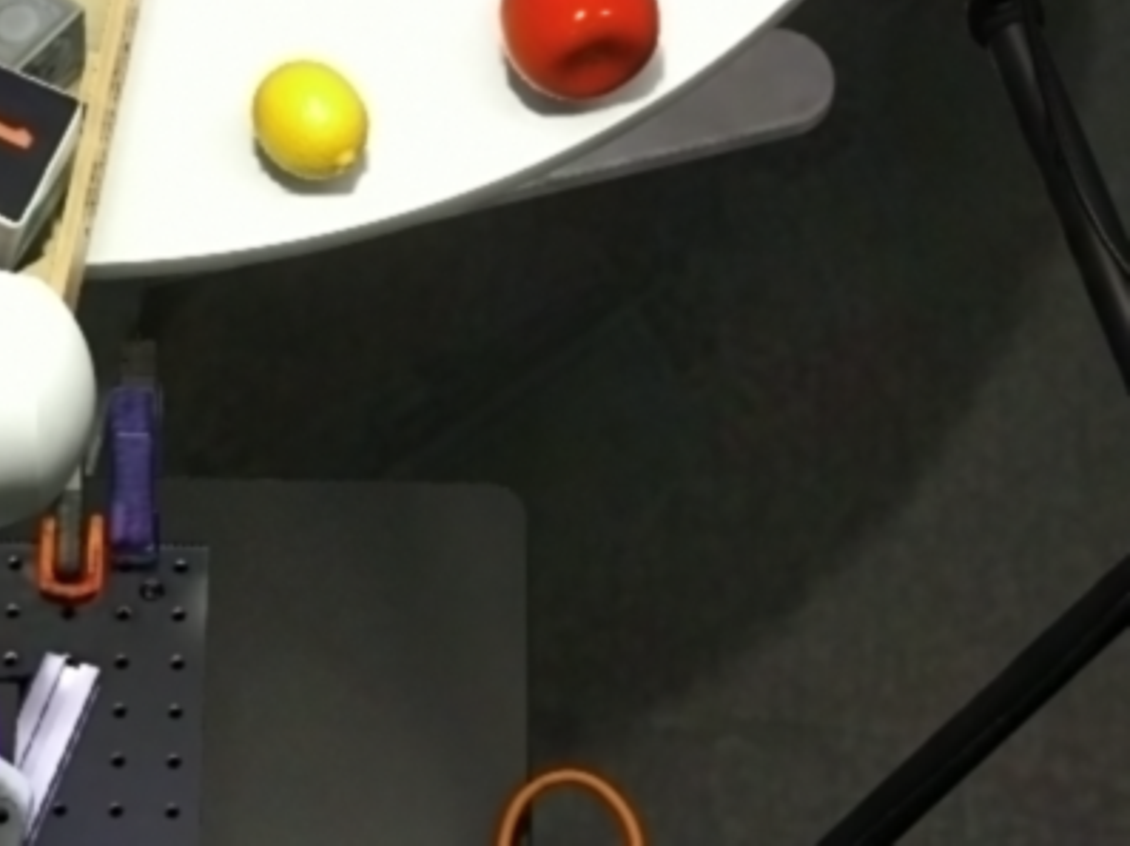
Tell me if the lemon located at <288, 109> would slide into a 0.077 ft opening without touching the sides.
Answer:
no
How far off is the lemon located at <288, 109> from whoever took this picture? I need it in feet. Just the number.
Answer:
9.1
